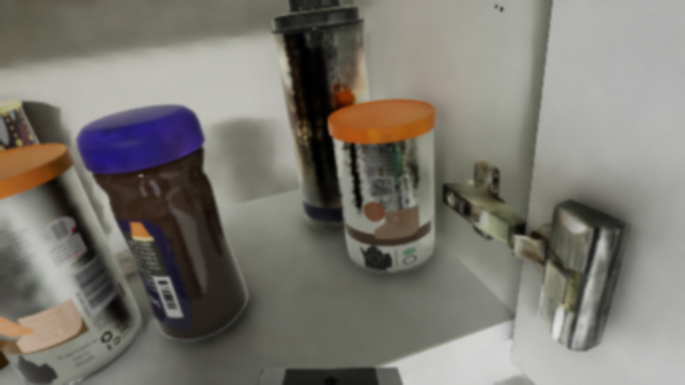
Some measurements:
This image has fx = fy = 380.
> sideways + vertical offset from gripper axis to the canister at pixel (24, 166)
left by 6.4 inches; up by 2.2 inches
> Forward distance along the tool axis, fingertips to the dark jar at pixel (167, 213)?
5.1 inches
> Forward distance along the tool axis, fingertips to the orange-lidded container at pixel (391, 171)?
6.6 inches
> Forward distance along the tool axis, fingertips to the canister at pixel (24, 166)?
4.7 inches
